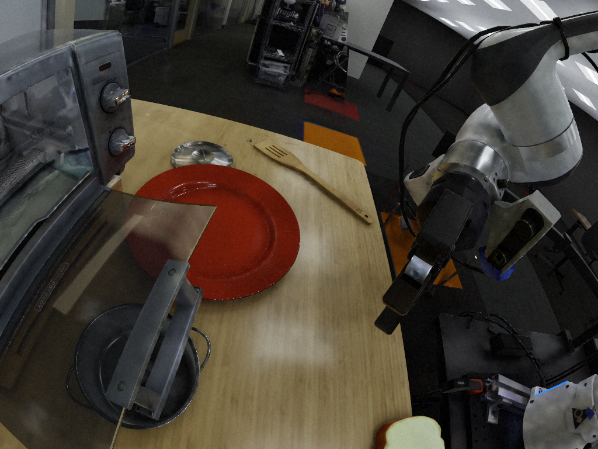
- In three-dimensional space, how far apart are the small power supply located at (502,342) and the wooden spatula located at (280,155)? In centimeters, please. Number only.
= 64.4
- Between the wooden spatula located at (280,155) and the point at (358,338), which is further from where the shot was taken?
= wooden spatula located at (280,155)
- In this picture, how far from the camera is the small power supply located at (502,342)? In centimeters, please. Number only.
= 44.5
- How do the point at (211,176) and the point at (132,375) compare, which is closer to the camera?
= point at (132,375)
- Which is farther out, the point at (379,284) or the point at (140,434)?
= point at (379,284)
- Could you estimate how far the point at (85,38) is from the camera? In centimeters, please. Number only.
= 17.7
